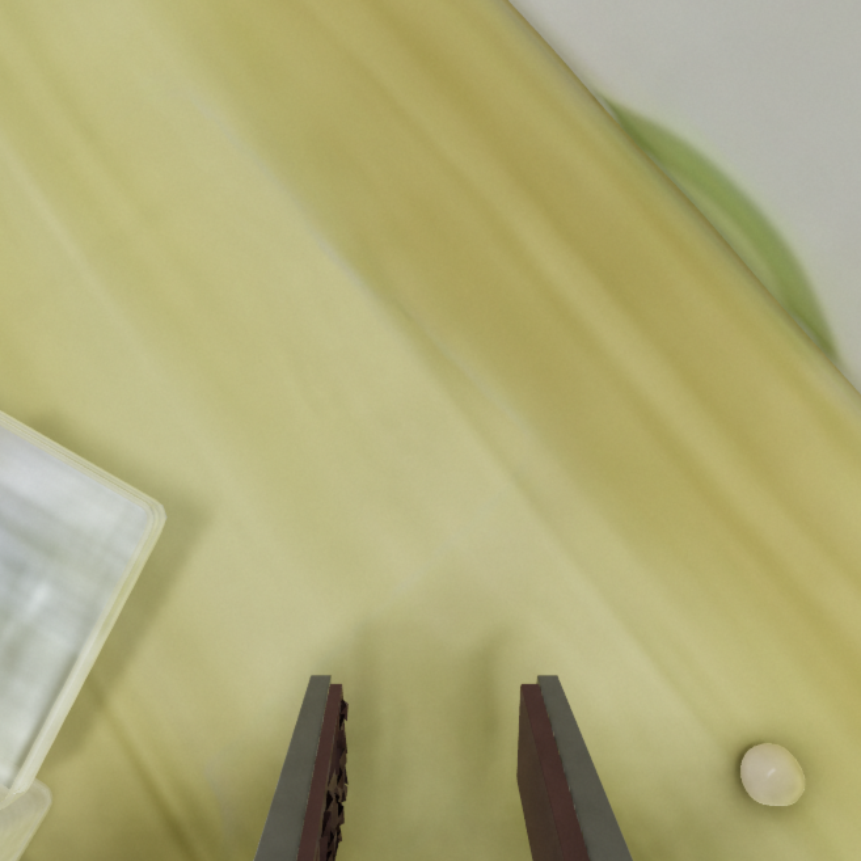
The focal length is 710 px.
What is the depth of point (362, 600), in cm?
17.7
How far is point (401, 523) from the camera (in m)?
0.182
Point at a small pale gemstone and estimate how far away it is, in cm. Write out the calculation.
Location: (777, 769)
Edges: (740, 774), (803, 774)
Size in pixels = 803 - 740 = 63 px
Actual size ≈ 1.4 cm
Depth = focal length * actual size / size in pixels = 710 * 1.4 / 63 = 15.8 cm
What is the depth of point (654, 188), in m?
0.205
